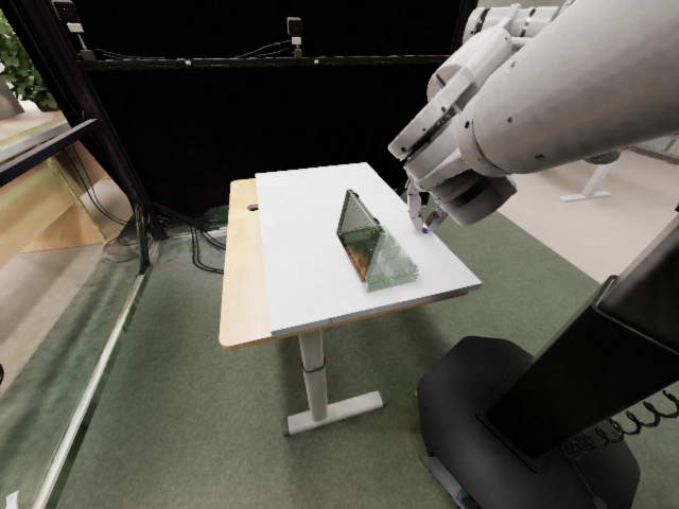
- Taking depth into account, what's the distance between the grey green compartment box near (371, 241) and pixel (107, 296)? I need it in cm. Just the number.
= 169.1
- Taking depth into account, what's the distance between pixel (460, 368) and pixel (449, 417)? I need it in cm. Just the number.
= 17.5
- Taking depth into account, what's the distance between pixel (175, 191) and pixel (448, 474)? I need it in cm. Just the number.
= 213.5
- Taking depth into account, what's the distance between pixel (169, 126) and pixel (661, 74)? I need it in cm. Just the number.
= 202.0
